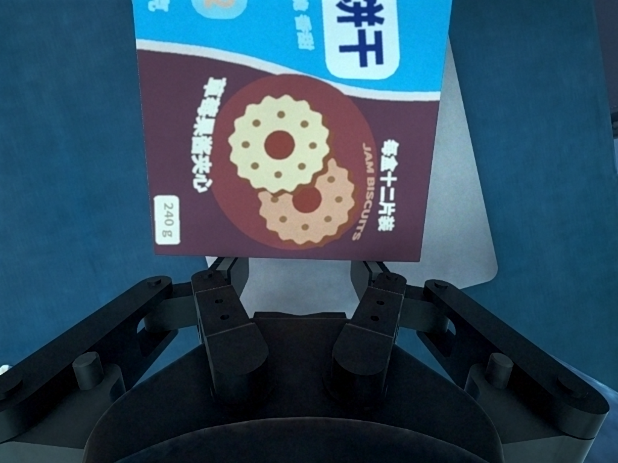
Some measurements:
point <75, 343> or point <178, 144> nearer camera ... Point <75, 343>
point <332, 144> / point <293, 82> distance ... 3.2 centimetres
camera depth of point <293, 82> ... 11.4 centimetres
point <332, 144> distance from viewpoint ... 11.8 centimetres
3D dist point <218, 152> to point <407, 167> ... 8.9 centimetres
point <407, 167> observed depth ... 12.0 centimetres
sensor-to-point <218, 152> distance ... 11.8 centimetres
